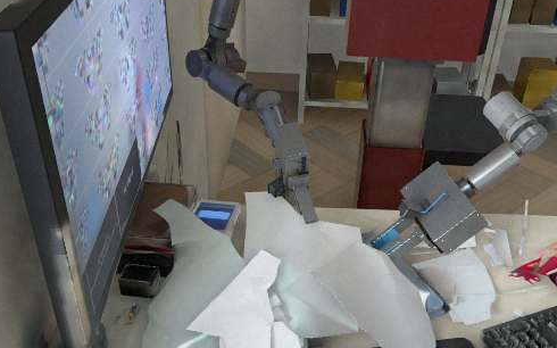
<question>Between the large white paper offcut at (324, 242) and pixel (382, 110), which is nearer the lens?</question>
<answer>large white paper offcut at (324, 242)</answer>
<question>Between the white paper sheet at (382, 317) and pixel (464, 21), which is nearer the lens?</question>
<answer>white paper sheet at (382, 317)</answer>
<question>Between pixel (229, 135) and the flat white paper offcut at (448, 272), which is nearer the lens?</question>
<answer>flat white paper offcut at (448, 272)</answer>
